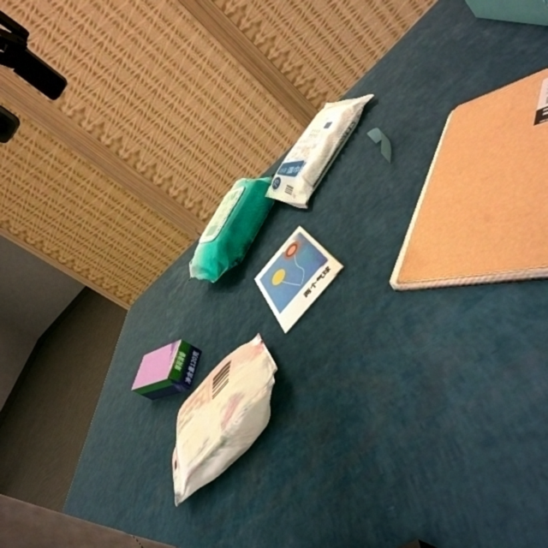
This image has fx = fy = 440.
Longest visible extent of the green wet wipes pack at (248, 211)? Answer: Roughly 0.175 meters at its longest.
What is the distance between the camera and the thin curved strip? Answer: Roughly 0.508 meters from the viewpoint.
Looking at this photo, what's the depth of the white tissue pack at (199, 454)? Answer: Approximately 0.409 meters.
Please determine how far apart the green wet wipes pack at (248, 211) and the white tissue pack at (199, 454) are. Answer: The distance is about 0.355 meters.
